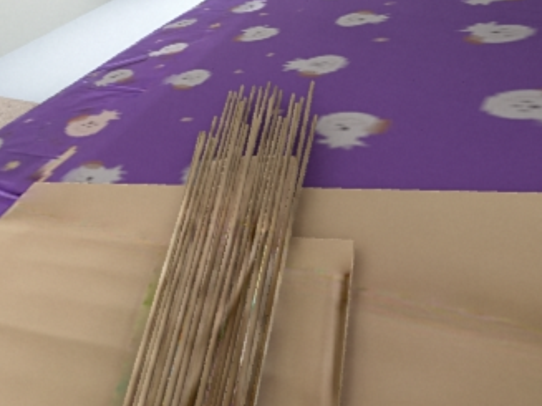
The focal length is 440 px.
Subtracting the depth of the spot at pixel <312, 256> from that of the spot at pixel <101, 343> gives -38 millimetres.
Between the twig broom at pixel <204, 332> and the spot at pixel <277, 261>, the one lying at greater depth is the spot at pixel <277, 261>.
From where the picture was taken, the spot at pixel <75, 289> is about 196 millimetres away.
